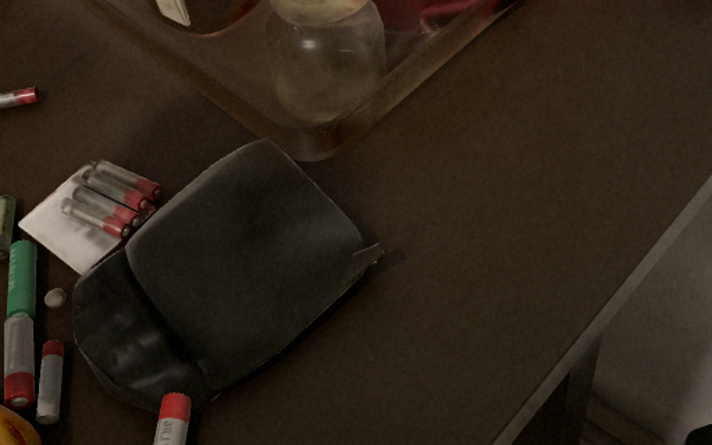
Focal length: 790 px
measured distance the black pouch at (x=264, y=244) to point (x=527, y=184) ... 15.4 cm
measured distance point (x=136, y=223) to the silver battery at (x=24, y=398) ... 11.5 cm
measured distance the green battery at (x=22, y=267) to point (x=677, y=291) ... 67.9 cm
